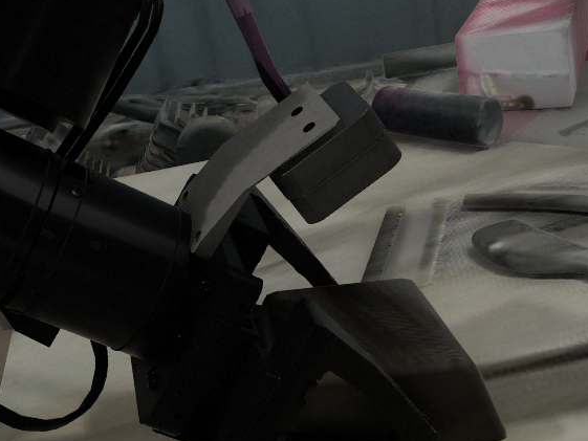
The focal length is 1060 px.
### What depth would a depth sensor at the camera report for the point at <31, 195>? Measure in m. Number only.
0.350

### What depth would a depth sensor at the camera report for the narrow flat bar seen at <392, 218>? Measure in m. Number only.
0.616

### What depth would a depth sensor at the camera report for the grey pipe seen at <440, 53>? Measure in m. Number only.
0.998

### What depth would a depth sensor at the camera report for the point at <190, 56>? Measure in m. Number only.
1.923

